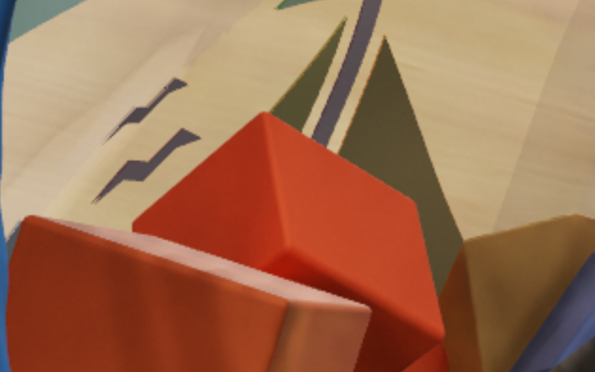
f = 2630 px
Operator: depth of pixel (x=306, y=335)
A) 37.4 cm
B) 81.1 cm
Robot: A
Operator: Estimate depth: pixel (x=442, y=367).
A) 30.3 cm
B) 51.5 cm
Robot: B
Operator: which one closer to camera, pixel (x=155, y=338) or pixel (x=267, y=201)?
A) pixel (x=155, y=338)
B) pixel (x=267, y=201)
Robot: A
